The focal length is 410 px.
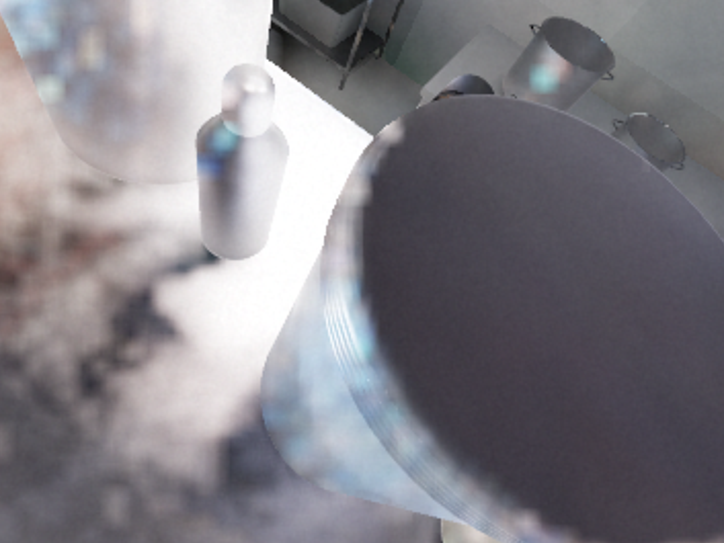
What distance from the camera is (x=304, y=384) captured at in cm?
10.7

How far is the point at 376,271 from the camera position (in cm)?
6.7

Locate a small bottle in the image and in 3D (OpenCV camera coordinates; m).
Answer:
(230, 185), at (-0.053, -0.035, 0.156)

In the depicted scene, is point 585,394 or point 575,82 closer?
point 585,394

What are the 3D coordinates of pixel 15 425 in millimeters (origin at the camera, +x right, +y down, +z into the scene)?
(-144, 63, 164)

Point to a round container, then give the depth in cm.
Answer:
(505,332), 7.0 cm

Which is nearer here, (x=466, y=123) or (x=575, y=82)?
(x=466, y=123)

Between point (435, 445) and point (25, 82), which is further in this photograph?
point (25, 82)

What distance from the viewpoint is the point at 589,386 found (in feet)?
0.232

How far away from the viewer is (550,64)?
152.4 centimetres

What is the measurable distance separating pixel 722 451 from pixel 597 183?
0.052 metres

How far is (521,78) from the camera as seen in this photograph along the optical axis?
1633 mm

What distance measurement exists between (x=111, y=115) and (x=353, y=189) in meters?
0.159

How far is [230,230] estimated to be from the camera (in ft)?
0.619

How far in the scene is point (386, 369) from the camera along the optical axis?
2.45 inches

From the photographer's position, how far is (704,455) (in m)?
0.073

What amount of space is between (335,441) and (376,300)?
5.2 cm

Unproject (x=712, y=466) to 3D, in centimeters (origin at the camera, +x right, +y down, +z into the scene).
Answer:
(5.4, 3.0, 7.2)

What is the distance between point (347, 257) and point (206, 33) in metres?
0.137
